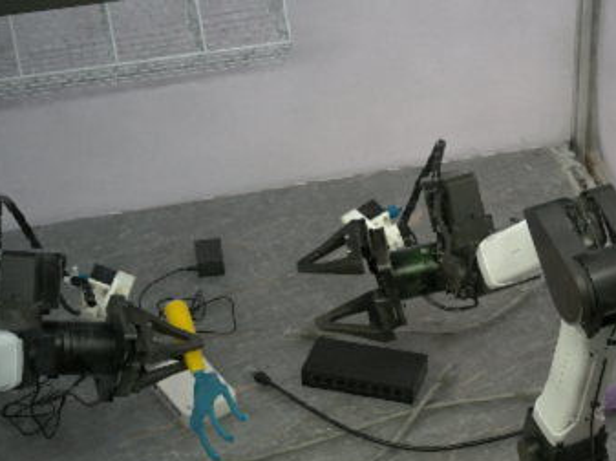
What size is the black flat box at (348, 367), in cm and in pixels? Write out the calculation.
Real size: about 14.6 cm
Edge pixels: (305, 360), (423, 380)
Size in pixels = sqrt((423 - 305)^2 + (380 - 360)^2) = 120 px
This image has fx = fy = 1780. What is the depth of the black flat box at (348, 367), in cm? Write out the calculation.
Distance from the camera = focal length * real size / size in pixels = 1780 * 14.6 / 120 = 216.6 cm
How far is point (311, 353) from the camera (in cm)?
216.8
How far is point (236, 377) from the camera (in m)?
2.170
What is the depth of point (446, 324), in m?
2.261
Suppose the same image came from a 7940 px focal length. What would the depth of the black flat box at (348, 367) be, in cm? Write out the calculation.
Distance from the camera = focal length * real size / size in pixels = 7940 * 14.6 / 120 = 966.0 cm
